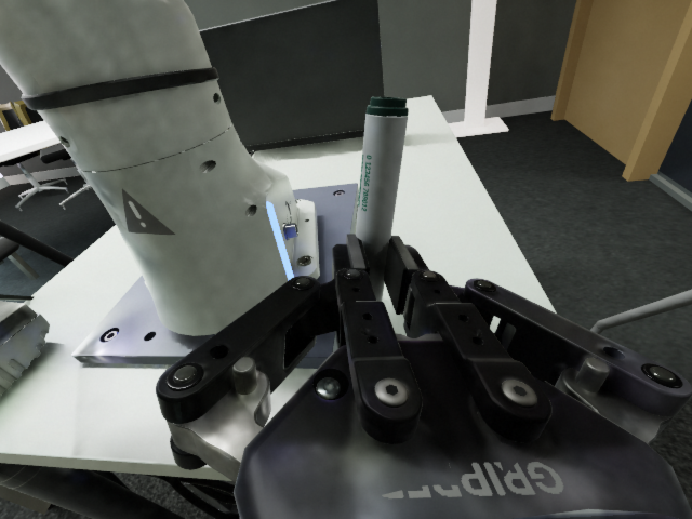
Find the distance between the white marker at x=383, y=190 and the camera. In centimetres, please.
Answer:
roughly 13.3 cm
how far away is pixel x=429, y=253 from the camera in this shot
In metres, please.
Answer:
roughly 0.343 m
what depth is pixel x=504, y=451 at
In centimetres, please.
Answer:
roughly 6.2 cm
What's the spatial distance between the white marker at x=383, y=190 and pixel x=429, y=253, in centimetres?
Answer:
roughly 22.4 cm
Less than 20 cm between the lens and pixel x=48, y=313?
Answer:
no
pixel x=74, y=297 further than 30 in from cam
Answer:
no
